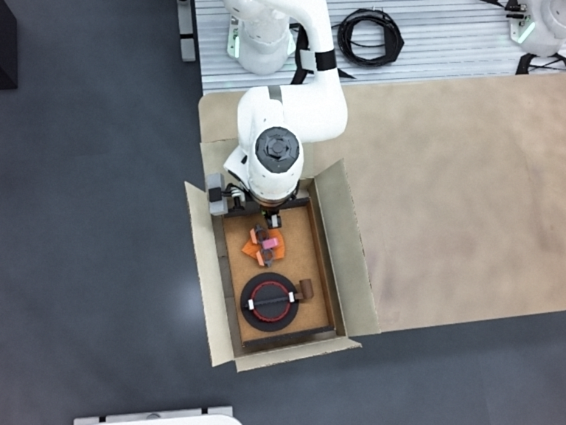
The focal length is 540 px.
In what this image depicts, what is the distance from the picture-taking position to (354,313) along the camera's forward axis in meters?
1.076

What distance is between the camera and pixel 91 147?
2.158m

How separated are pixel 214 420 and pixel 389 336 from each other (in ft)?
3.619

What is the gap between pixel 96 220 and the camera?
209.8cm

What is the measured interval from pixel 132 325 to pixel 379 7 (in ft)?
4.622

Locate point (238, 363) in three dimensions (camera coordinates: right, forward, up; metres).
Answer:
(-0.085, 1.025, -0.288)

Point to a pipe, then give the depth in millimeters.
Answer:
(306, 286), 1092 millimeters

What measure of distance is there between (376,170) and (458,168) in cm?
20.7

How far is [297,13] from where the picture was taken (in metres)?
0.814

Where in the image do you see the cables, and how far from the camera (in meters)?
[382, 64], 1.474 meters

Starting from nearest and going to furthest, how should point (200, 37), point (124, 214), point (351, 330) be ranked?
point (351, 330), point (200, 37), point (124, 214)

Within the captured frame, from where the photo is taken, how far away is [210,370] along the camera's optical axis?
6.640 feet

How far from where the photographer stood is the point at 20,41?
222.1 cm

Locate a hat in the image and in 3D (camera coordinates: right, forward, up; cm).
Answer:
[274, 287], at (-1.7, 109.9, -15.3)

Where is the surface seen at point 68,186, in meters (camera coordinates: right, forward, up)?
(-0.846, 2.114, 0.103)

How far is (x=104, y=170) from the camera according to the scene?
2.144m

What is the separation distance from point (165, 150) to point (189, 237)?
1.227 ft

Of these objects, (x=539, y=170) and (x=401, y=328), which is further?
(x=539, y=170)

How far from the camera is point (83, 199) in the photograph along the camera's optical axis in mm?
2110

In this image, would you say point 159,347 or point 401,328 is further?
point 159,347
